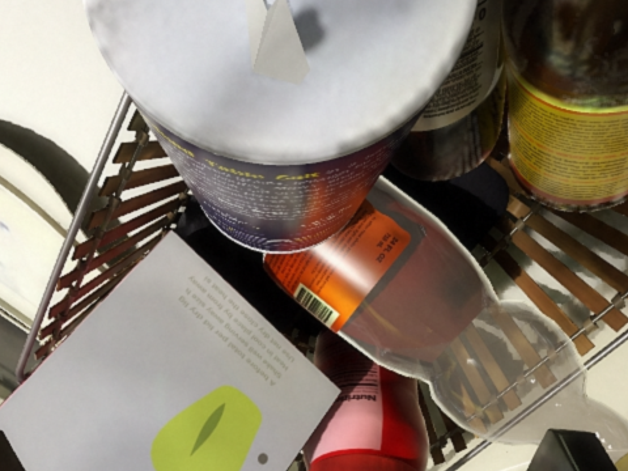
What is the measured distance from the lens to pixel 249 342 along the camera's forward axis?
24.3 centimetres

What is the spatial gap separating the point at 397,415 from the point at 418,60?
0.200 m

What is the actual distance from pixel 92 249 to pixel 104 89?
0.332 ft

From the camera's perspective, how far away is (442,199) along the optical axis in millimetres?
306

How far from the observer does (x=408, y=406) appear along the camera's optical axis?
27.2cm

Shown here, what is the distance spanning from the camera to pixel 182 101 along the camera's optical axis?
10.7 centimetres

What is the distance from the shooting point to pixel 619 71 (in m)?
0.158

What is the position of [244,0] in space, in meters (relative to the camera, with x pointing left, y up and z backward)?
(0.015, 0.048, -0.112)

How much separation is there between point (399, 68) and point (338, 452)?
202mm

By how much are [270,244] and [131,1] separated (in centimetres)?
11.7

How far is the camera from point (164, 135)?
0.387 feet

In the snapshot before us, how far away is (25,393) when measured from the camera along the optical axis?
7.71 inches

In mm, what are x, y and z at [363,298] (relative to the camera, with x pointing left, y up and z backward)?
(-23, -32, -245)

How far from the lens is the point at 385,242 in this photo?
242mm

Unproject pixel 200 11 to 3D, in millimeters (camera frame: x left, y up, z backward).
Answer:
(24, 46, -111)

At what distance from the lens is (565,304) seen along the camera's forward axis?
0.368 metres
